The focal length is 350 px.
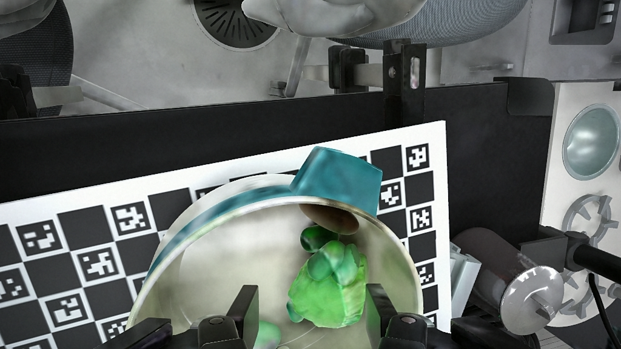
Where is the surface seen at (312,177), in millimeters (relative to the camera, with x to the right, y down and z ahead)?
(1, 1, 136)

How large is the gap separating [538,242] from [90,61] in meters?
0.986

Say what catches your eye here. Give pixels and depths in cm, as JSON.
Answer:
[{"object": "green toy", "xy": [337, 304], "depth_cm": 17.7}, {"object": "small pot lid", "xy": [521, 313], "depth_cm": 24.8}]

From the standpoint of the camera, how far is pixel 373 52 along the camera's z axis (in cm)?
105.6

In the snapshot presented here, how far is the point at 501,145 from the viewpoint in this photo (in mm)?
296

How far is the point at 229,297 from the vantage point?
0.644 ft

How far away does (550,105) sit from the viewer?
0.975 feet

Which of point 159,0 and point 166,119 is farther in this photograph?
point 159,0

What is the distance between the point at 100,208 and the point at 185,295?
62 mm

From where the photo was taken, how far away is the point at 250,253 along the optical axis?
0.194 metres

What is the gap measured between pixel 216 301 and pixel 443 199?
14.9 centimetres

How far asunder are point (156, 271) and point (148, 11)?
0.937m

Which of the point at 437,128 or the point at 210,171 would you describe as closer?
the point at 210,171

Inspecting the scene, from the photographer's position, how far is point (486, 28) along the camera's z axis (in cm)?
61.6

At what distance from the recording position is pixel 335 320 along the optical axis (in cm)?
18.1

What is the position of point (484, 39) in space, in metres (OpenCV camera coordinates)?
(0.434, -0.338, 0.877)

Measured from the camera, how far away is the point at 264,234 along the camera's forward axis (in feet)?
0.635

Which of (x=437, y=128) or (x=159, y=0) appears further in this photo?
(x=159, y=0)
